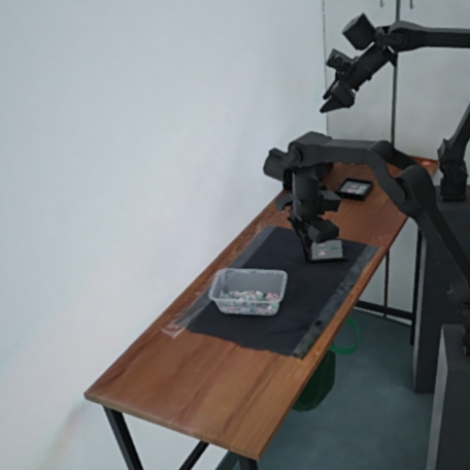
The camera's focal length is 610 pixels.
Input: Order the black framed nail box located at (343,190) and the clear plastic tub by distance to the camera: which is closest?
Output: clear plastic tub
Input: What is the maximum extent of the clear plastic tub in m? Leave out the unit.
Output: 0.17
